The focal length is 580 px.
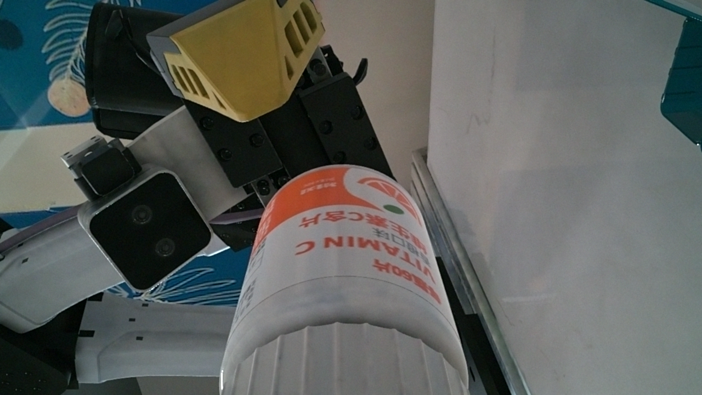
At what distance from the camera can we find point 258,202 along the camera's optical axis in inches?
13.98

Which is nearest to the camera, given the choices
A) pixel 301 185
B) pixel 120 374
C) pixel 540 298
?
pixel 301 185

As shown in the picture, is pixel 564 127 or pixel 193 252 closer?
pixel 193 252

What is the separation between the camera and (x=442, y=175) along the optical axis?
0.668m

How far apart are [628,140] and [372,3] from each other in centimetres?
47.7

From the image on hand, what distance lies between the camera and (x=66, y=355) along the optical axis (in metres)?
0.452

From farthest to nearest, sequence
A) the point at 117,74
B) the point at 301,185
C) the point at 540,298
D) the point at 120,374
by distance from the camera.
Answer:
the point at 120,374 → the point at 540,298 → the point at 117,74 → the point at 301,185

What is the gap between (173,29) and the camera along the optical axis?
0.622 feet

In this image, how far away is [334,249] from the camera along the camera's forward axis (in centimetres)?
10.3

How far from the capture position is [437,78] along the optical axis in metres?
0.657

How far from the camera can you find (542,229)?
0.396 m

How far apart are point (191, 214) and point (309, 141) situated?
61 mm

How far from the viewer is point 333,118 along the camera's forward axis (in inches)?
9.89

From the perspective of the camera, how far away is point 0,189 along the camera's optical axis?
0.779m

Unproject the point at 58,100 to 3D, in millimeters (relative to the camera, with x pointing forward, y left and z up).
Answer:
(722, 364, 120)

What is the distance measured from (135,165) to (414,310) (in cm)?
18.8

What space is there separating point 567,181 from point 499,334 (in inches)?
8.39

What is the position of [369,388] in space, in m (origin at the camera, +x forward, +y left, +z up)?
(0.074, -0.002, -0.024)

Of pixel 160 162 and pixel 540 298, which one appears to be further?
pixel 540 298

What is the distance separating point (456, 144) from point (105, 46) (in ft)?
1.261

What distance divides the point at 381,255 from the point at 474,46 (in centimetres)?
44.6

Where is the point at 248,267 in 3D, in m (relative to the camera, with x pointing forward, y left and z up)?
(0.122, 0.021, -0.015)

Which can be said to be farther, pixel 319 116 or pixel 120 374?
pixel 120 374
